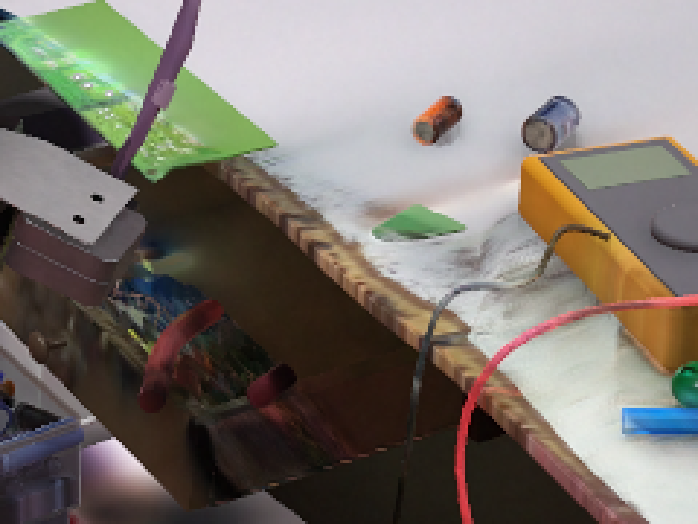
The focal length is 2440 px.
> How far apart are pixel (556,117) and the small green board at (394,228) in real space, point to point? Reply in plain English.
Approximately 11 cm.
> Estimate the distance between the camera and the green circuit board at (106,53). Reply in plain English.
Maybe 115 cm.
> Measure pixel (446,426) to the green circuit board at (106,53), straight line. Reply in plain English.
26 cm
